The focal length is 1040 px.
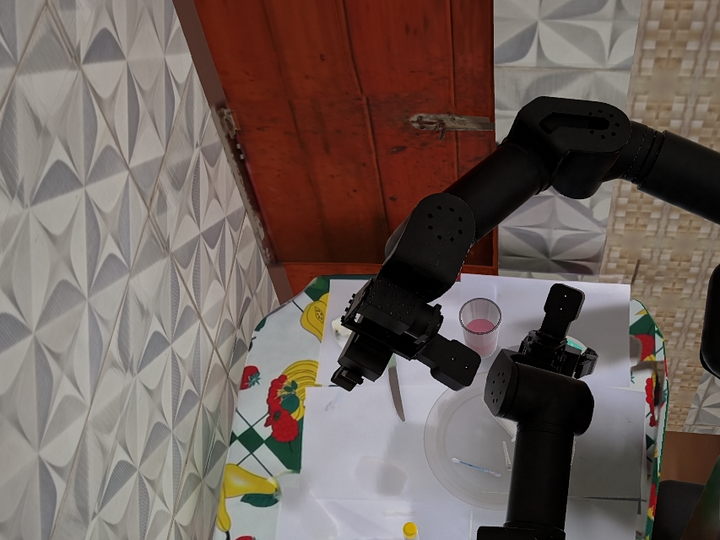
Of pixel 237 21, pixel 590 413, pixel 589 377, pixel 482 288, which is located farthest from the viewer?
pixel 482 288

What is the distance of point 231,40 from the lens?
1520 mm

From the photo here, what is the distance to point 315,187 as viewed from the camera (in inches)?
70.93

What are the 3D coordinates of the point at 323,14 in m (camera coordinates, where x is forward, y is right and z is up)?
(1.452, -0.051, 0.356)

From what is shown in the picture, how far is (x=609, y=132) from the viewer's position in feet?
4.16

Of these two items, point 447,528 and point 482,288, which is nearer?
point 447,528

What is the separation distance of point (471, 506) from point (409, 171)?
0.55 m

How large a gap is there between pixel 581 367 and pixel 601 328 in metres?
0.22

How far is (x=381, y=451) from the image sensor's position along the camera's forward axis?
66.06 inches

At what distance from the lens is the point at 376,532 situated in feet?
5.27

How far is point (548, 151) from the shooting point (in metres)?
1.28

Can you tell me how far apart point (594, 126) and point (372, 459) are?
672mm

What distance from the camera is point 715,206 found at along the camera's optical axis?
131.1cm

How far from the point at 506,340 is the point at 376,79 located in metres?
0.51

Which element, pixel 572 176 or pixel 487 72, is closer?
pixel 572 176

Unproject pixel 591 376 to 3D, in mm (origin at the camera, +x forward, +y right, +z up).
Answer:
(1708, 380, -176)

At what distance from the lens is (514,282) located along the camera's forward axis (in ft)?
5.98
